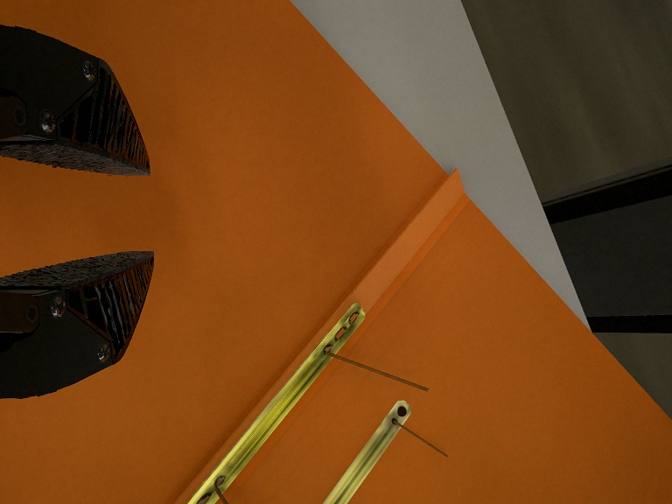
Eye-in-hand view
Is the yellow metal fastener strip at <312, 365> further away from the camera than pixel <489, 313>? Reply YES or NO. NO.
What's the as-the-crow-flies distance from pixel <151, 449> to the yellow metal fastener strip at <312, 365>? 83 millimeters.
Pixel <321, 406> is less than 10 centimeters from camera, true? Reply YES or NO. NO.
